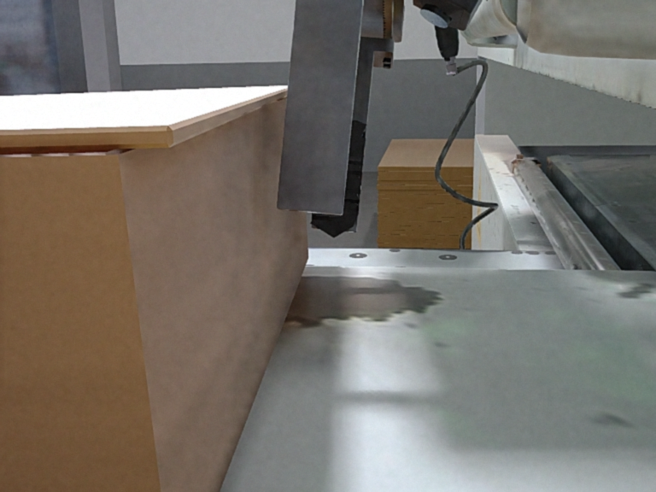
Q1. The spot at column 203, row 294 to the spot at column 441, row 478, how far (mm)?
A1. 72

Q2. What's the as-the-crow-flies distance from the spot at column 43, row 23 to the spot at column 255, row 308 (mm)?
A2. 930

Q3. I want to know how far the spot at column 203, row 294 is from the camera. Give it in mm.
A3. 167

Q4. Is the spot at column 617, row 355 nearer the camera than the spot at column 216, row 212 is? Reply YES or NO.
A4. NO

